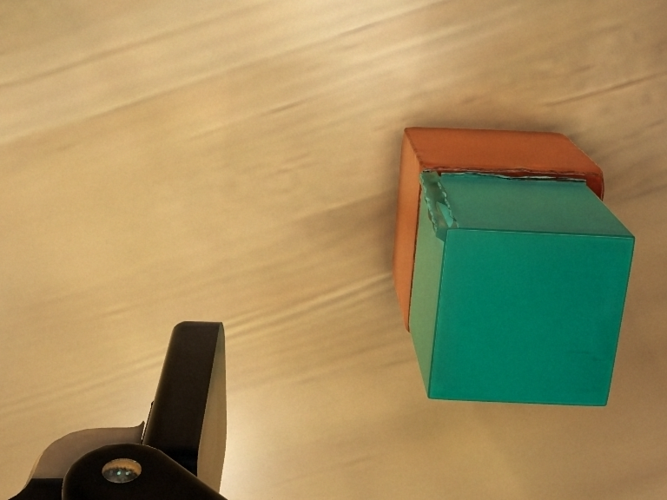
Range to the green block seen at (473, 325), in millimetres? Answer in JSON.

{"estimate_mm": 249}

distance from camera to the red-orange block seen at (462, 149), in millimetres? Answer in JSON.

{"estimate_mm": 302}

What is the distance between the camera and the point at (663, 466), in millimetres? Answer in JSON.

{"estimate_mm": 374}

